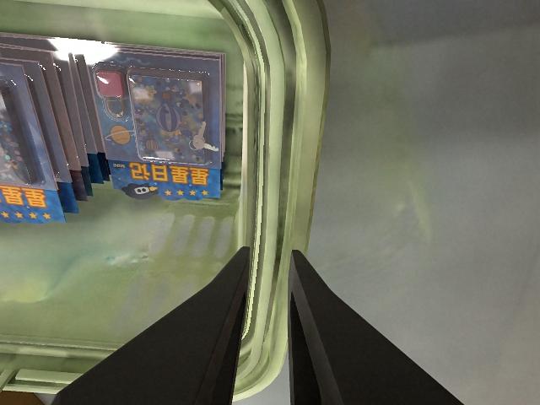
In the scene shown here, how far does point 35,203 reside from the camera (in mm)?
240

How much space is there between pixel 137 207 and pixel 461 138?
1.014 ft

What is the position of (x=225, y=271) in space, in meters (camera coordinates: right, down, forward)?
(-0.012, 0.019, 0.089)

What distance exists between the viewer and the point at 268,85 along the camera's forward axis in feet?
0.358

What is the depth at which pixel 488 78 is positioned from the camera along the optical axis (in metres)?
0.264

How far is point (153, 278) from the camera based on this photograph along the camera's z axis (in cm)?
24.3

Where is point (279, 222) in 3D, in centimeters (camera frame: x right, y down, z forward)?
(0.4, 0.9, 14.1)

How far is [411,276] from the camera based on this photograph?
1.248ft

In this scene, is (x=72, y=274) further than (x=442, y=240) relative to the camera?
No

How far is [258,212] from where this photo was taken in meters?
0.139

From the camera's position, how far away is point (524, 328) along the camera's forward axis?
420 millimetres

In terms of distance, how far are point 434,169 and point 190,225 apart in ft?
0.785

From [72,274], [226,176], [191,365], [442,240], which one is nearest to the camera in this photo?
[191,365]

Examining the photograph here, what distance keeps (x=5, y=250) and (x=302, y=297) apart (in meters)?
0.277

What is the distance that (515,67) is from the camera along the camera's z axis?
259mm

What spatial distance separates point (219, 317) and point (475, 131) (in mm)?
310

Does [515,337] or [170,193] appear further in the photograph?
[515,337]
